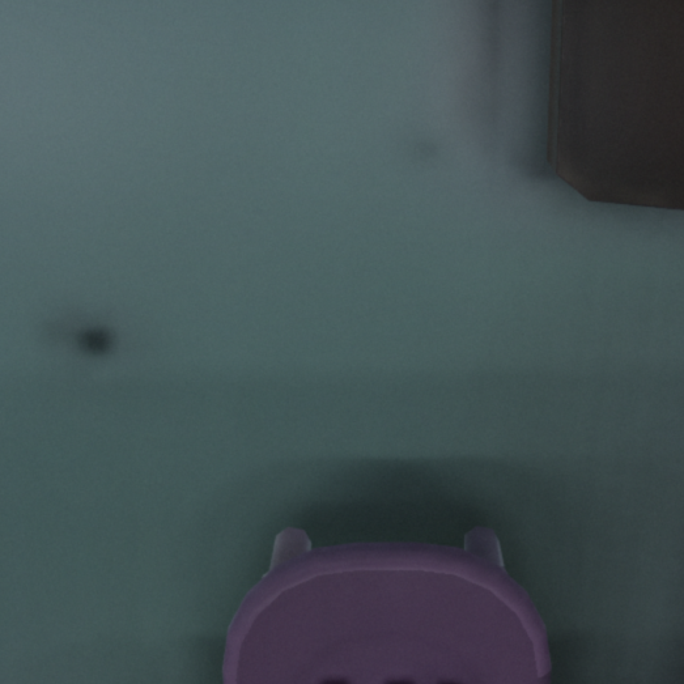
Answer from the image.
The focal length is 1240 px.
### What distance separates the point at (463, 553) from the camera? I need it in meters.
0.104 meters

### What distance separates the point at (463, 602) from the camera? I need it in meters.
0.103 meters

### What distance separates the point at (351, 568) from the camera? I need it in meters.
0.103 meters

